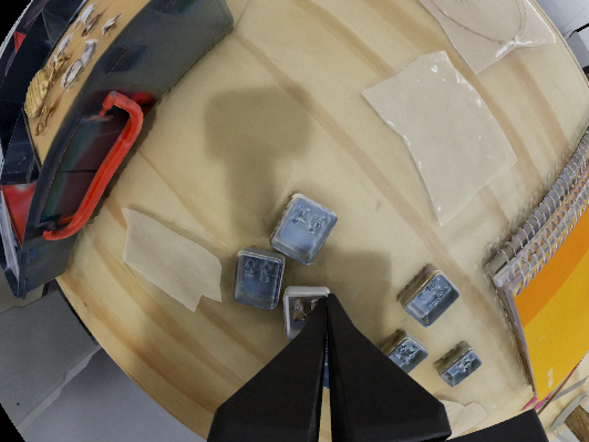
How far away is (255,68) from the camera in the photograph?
10.1cm

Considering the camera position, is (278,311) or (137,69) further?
(278,311)

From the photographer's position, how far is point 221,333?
12.3 cm

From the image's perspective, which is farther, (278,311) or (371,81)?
(278,311)

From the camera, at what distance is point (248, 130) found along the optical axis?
105mm

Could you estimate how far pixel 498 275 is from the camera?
0.09m

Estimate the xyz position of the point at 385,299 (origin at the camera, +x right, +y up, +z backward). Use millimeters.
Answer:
(44, -38, -110)

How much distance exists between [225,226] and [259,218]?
0.056 feet

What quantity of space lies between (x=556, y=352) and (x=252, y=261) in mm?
206

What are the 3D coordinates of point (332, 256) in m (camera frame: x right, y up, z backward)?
(0.017, -0.016, -0.110)

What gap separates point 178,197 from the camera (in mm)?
114

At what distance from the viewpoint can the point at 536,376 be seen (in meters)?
0.08

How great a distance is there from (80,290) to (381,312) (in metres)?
0.21

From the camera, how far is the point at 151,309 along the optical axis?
127mm

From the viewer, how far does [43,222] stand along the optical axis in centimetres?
8.1

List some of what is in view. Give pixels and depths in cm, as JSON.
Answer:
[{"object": "organizer case", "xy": [136, 54], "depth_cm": 6.8}, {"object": "grey earring box", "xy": [461, 369], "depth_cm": 10.4}, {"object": "orange spiral notebook", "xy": [561, 295], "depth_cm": 7.6}, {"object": "plastic bag", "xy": [456, 113], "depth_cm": 9.0}]

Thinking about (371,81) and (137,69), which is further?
(371,81)

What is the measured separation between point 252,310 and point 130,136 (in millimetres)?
104
